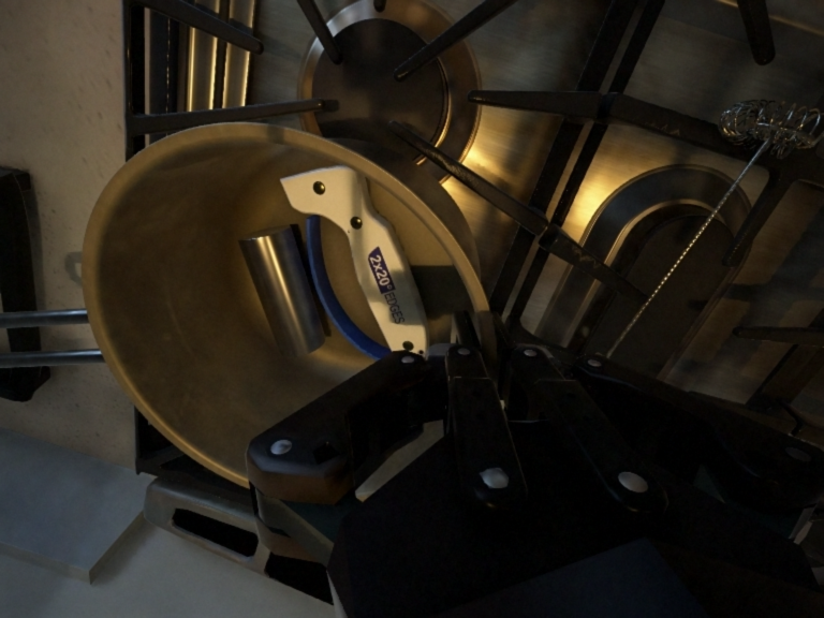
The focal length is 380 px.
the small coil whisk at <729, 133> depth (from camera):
18 cm
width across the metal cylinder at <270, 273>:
3 cm
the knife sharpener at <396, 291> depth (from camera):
23 cm
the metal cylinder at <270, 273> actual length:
8 cm
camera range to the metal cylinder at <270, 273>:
22 cm
